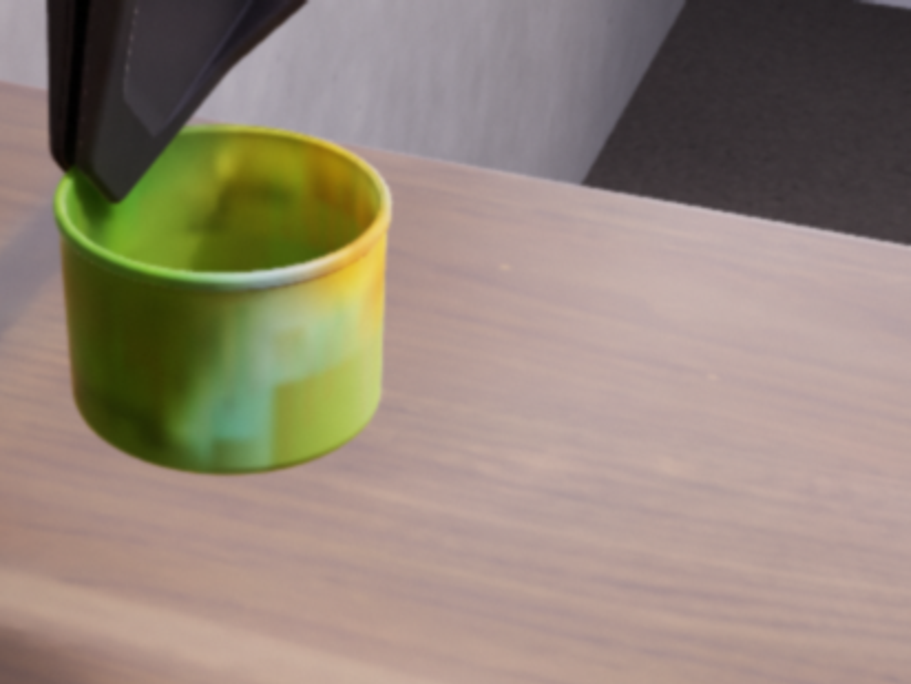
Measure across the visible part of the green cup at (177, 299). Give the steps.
Actual span ≈ 4.7 cm
Edges: (64, 299), (384, 299)
Span in the image = 384 − 64 = 320 px
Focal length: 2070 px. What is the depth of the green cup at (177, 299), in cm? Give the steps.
Depth = focal length × actual span / span in the image = 2070 × 4.7 / 320 = 30.4 cm
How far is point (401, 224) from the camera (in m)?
0.530
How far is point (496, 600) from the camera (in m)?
0.398
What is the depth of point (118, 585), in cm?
40.0
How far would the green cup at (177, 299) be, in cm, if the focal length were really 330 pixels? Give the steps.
Depth = focal length × actual span / span in the image = 330 × 4.7 / 320 = 4.8 cm
